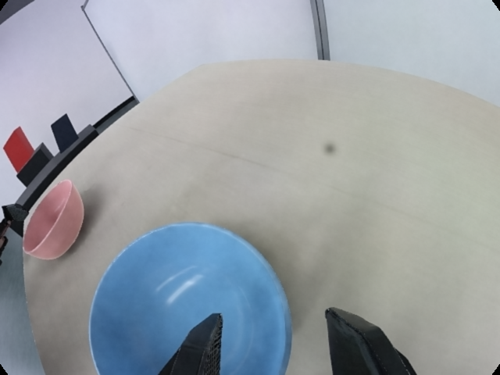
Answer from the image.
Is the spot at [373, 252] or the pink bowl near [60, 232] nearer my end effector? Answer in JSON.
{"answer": "spot at [373, 252]"}
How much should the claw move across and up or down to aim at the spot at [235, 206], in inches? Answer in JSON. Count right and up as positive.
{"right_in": -0.9, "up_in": 0.4}
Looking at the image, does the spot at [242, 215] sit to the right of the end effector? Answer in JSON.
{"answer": false}
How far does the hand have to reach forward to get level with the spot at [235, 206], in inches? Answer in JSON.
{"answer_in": 5.3}
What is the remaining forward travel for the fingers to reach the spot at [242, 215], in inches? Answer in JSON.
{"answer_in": 4.9}
